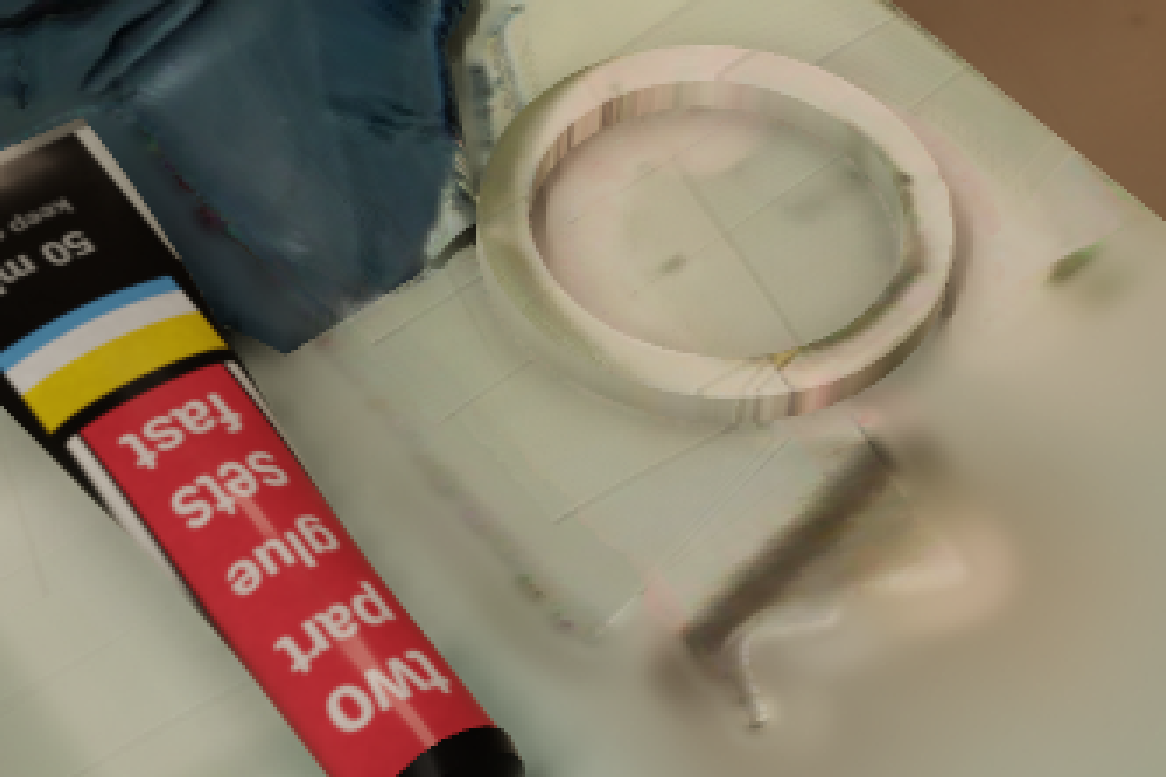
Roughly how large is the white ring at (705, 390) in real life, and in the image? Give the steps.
Physical size: about 9.5 cm
Edges: (477, 234), (955, 234)
Apparent size = 955 - 477 = 478 px
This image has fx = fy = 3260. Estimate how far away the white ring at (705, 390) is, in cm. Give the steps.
Depth = focal length * physical size / apparent size = 3260 * 9.5 / 478 = 64.8 cm
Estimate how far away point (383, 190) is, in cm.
64.5
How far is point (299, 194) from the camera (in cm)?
63.8
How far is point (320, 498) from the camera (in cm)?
58.3
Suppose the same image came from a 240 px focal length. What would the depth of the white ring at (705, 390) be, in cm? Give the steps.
Depth = focal length * physical size / apparent size = 240 * 9.5 / 478 = 4.8 cm
